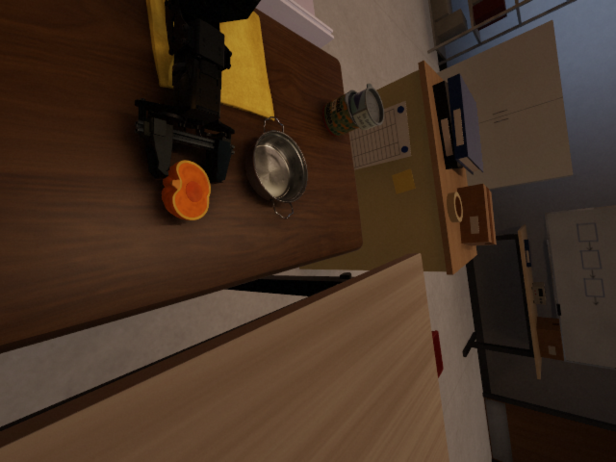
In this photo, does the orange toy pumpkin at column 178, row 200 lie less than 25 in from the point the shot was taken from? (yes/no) Yes
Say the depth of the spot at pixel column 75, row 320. ~8.8 in
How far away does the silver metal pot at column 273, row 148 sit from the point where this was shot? ~15.8 in
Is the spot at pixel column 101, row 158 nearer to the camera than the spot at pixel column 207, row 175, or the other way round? The spot at pixel column 101, row 158
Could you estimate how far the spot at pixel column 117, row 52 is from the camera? ~10.4 in
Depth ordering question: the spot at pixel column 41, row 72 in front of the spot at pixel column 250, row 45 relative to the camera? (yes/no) Yes
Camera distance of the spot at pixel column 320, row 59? ~20.3 in
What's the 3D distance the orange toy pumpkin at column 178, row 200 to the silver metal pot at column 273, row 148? ~7.2 in
